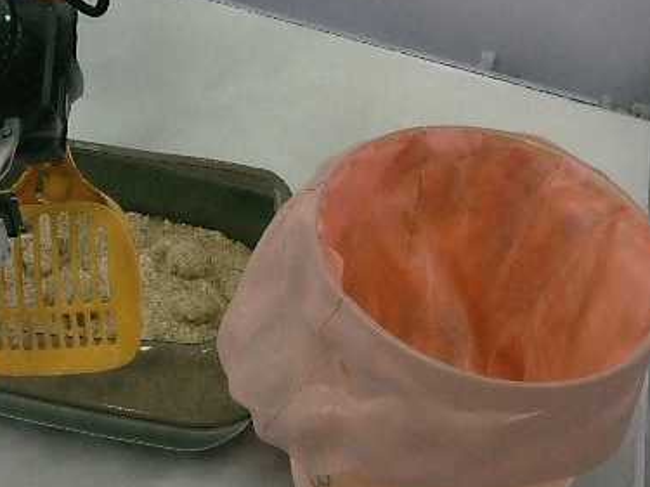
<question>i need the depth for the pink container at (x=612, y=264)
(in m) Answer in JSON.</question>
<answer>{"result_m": 0.76}</answer>
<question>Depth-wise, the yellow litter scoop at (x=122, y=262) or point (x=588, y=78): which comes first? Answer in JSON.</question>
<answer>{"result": "yellow litter scoop at (x=122, y=262)"}</answer>
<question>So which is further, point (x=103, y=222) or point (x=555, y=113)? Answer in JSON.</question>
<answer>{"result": "point (x=555, y=113)"}</answer>
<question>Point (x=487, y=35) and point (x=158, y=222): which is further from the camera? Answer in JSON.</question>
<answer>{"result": "point (x=487, y=35)"}</answer>
